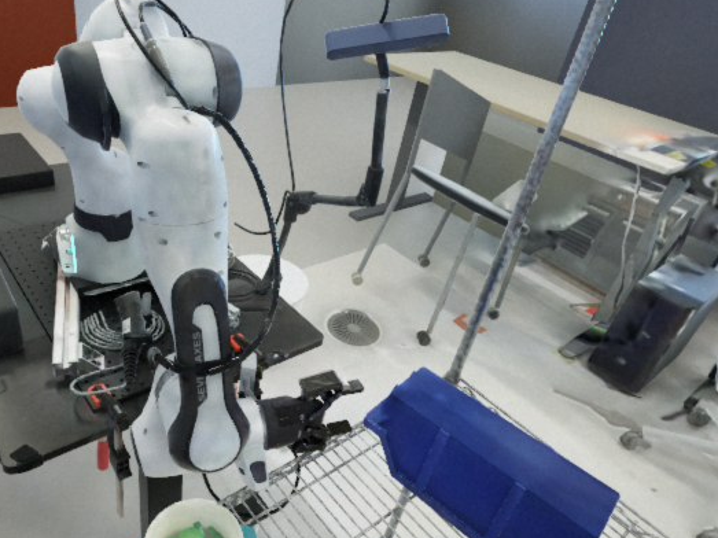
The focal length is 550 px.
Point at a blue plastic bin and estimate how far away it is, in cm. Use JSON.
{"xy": [549, 519], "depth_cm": 72.2}
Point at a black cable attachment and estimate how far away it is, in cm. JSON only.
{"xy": [136, 330], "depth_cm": 95.4}
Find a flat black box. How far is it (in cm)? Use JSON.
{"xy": [11, 154], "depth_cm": 152.1}
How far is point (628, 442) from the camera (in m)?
1.959
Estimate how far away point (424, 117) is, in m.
2.161
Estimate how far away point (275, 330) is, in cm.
110.5
